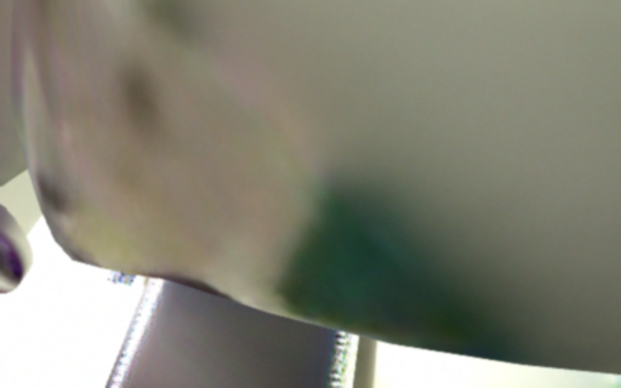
Give me the depth of the spot at (417, 29). In cm, please.
7.9 cm

Give me the depth of the spot at (493, 311). In cm, please.
9.9 cm

Give me the depth of the spot at (160, 306). In cm, please.
24.8 cm

